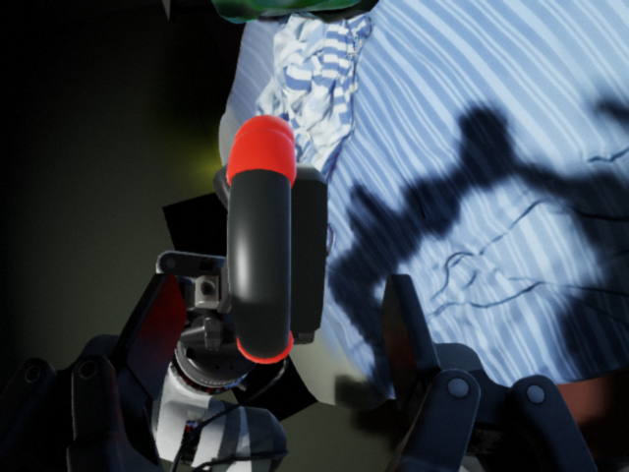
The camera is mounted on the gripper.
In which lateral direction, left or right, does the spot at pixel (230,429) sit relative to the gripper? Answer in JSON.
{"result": "left"}
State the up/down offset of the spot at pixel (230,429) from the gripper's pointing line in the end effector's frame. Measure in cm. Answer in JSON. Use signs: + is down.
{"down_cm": 27.0}
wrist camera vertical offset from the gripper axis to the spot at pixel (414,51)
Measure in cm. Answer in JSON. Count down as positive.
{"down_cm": -10.2}
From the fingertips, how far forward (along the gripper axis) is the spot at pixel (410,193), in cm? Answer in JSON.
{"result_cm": 38.6}
